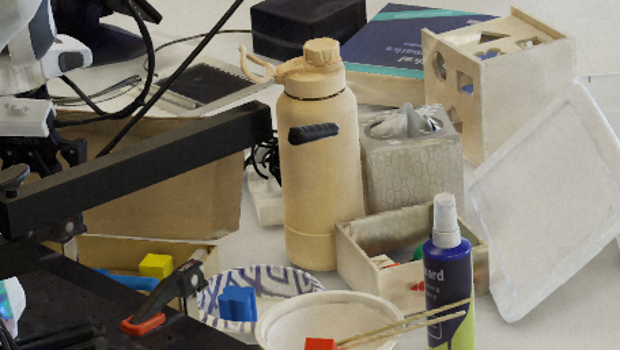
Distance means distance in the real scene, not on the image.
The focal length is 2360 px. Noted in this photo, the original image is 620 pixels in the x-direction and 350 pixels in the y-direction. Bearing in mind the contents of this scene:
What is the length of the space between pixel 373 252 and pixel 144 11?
2.286 ft

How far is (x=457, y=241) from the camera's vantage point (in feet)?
7.87

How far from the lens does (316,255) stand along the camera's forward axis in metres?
2.66

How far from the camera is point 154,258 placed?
2.66 m

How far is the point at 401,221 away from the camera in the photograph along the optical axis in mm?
2670

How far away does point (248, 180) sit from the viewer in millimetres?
2871

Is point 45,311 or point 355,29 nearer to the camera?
point 45,311

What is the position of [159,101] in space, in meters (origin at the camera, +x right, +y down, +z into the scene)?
(-0.200, -0.098, 3.143)

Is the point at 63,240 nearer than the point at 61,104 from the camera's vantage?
Yes

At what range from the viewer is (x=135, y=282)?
8.581 ft

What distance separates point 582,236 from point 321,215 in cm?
30.1

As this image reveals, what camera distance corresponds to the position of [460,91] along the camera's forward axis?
288.3 centimetres

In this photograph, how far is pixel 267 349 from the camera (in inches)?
94.45

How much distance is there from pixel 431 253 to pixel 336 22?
2.851 ft

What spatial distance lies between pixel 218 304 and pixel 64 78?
302mm

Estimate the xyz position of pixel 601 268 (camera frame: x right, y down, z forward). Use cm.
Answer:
(32.4, 10.4, 263.3)

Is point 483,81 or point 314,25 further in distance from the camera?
point 314,25
